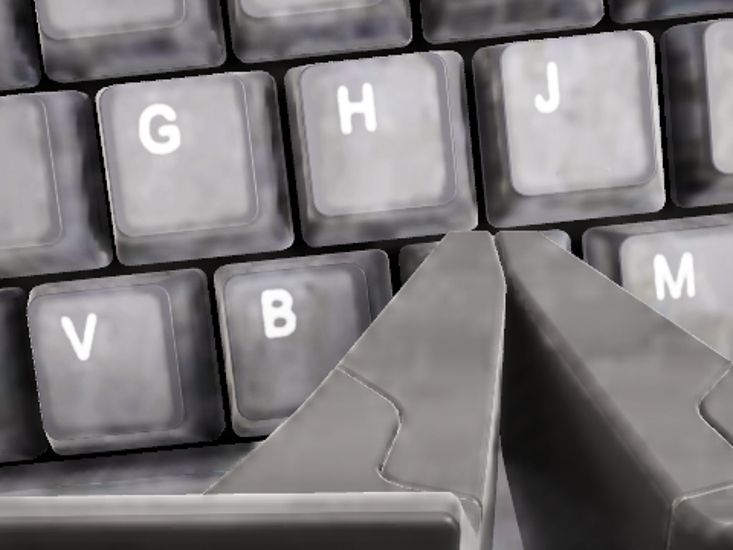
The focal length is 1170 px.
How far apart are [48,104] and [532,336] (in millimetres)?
53

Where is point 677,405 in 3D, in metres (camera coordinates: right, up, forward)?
(0.019, -0.008, 0.071)

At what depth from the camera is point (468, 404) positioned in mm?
72

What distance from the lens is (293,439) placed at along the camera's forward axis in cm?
6.8

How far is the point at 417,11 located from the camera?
12.3 cm

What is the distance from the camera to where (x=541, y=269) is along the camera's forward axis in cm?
9.6

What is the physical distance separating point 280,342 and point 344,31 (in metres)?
0.031

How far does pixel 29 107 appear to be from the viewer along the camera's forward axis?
0.367 feet

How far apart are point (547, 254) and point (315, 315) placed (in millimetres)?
25

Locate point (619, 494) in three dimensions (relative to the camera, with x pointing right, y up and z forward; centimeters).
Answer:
(1.5, -1.3, 7.0)

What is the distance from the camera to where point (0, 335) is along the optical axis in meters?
0.118

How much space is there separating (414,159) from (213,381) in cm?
3.1

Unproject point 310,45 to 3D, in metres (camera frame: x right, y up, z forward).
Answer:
(-0.005, 0.023, 0.115)

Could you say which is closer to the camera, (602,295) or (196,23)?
(602,295)

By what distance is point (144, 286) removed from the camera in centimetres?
11.4

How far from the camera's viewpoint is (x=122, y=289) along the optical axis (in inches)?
4.48

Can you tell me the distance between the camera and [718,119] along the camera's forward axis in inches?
4.32

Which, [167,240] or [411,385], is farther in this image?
[167,240]

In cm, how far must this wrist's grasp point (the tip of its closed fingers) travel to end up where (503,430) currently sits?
1.6

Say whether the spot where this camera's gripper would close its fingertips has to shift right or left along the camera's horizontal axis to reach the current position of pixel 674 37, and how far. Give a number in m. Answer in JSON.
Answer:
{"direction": "right", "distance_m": 0.018}

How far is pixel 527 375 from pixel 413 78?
0.034 m

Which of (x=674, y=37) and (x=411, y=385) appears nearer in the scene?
(x=411, y=385)

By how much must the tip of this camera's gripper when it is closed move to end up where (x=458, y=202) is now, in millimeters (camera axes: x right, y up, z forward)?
(-3, 8, 1)

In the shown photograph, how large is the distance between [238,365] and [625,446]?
5.4 cm
